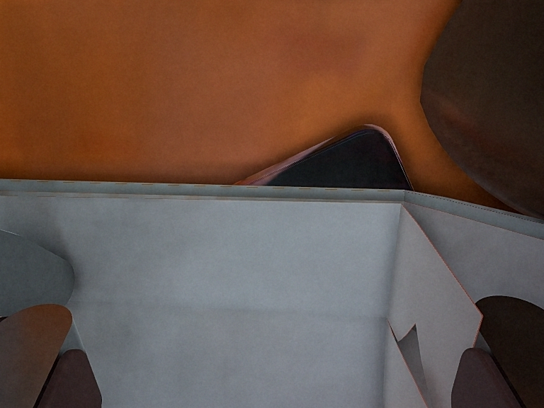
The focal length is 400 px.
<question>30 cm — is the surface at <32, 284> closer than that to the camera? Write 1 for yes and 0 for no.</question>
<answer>1</answer>
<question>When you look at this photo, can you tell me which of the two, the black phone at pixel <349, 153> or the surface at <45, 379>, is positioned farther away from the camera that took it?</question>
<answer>black phone at pixel <349, 153></answer>
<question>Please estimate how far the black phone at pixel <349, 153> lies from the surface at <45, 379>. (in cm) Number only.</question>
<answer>11.1</answer>
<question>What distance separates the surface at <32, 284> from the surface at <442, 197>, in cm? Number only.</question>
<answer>15.4</answer>
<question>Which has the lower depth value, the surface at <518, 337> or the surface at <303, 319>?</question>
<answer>surface at <518, 337></answer>
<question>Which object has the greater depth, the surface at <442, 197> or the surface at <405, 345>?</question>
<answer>surface at <405, 345></answer>
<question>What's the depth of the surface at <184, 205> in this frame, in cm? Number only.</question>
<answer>15.5</answer>
